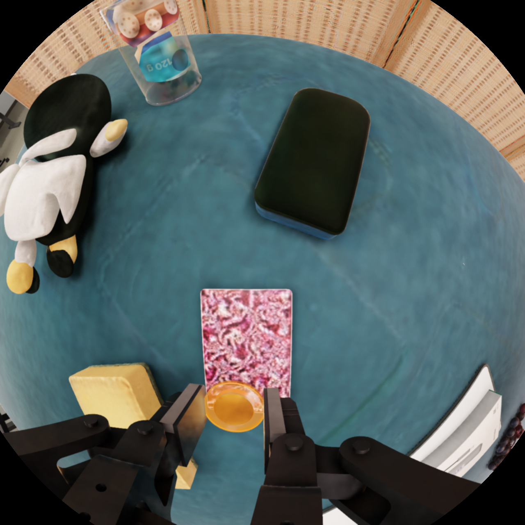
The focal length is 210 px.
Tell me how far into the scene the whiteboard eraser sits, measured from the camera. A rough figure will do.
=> Somewhere near 12 cm.
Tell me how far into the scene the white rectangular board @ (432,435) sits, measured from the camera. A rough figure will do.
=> Somewhere near 11 cm.
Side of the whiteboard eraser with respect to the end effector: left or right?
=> Confirmed: right.
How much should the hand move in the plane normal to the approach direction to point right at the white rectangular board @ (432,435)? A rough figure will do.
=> Roughly 18 cm to the right and 10 cm down.
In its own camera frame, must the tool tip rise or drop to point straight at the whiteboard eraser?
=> That's a move up.
